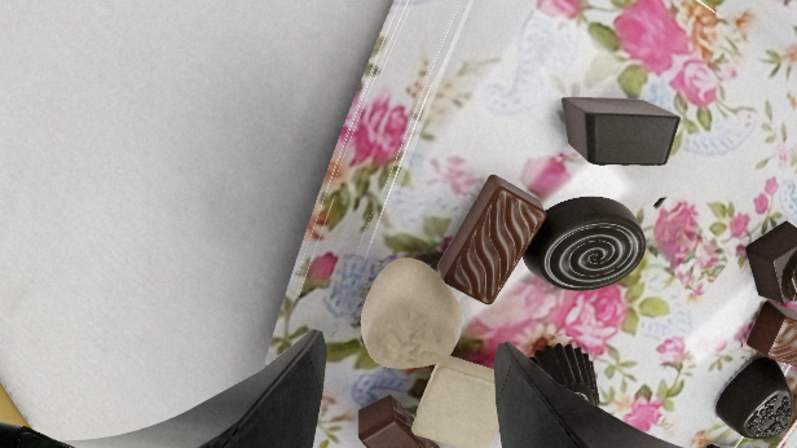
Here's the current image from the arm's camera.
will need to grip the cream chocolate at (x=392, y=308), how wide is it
Approximately 31 mm.
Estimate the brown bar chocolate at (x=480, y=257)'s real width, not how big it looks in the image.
21 mm, roughly.
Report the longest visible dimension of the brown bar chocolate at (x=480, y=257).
Estimated 35 mm.
